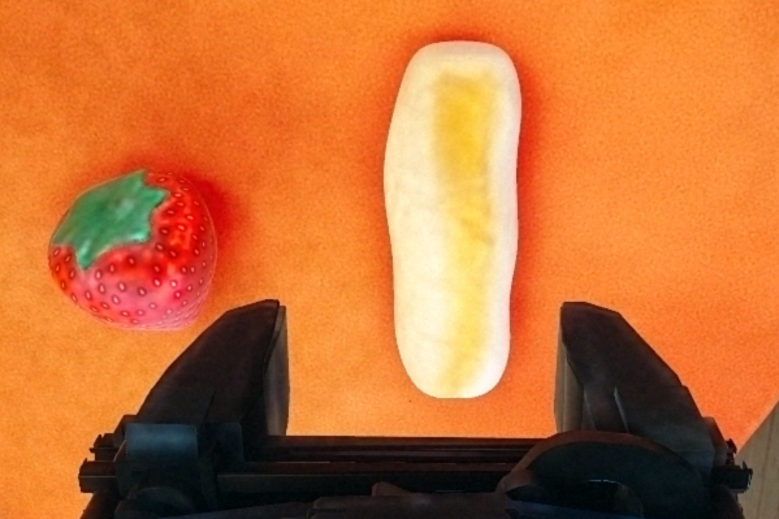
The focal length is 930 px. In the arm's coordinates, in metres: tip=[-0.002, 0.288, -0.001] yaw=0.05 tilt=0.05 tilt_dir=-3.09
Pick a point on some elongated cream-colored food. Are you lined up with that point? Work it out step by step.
Elongated cream-colored food: at (436, 158)
Going straight down, the gripper lands at: (433, 251)
Offset right in the picture ~ 0.001 m
Offset up in the picture ~ 0.024 m
Picture right, in the arm's axes = (cos(yaw), sin(yaw)) = (cos(0.05), sin(0.05)) = (0.999, 0.050)
Picture up, in the arm's axes = (-sin(yaw), cos(yaw)) = (-0.050, 0.999)
Move = offset right * picture right + offset up * picture up = 0.001 * (0.999, 0.050) + 0.024 * (-0.050, 0.999) = (0.000, 0.024) m
Target = tip + move = (-0.002, 0.288) + (0.000, 0.024) = (-0.002, 0.312) m
Length of the move = sqrt(0.000**2 + 0.024**2) = 0.024 m
Lined up (within 0.02 m)? 0.024 >= 0.02, so no
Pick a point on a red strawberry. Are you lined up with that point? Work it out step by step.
Red strawberry: at (125, 251)
Going straight down, the gripper lands at: (433, 251)
Offset right in the picture ~ -0.072 m
Offset up in the picture ~ 0.004 m
Picture right, in the arm's axes = (cos(yaw), sin(yaw)) = (cos(0.05), sin(0.05)) = (0.999, 0.050)
Picture up, in the arm's axes = (-sin(yaw), cos(yaw)) = (-0.050, 0.999)
Move = offset right * picture right + offset up * picture up = -0.072 * (0.999, 0.050) + 0.004 * (-0.050, 0.999) = (-0.072, 0.000) m
Target = tip + move = (-0.002, 0.288) + (-0.072, 0.000) = (-0.074, 0.288) m
Length of the move = sqrt((-0.072)**2 + 0.000**2) = 0.072 m
Lined up (within 0.02 m)? 0.072 >= 0.02, so no
